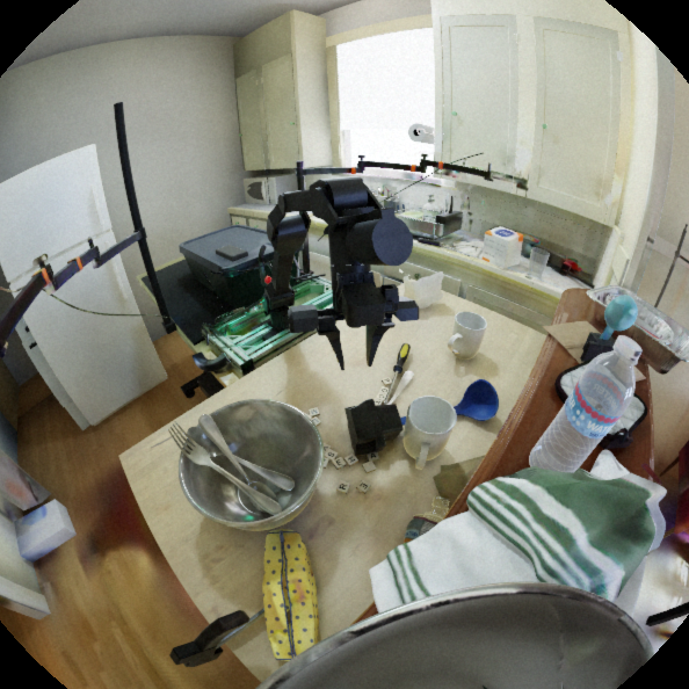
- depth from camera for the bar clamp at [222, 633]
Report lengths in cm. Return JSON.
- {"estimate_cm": 19.6}
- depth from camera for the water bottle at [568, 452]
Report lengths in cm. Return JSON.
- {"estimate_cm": 24.2}
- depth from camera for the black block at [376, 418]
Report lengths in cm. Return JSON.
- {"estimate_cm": 51.0}
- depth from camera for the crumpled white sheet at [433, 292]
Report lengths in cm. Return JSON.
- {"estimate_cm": 88.7}
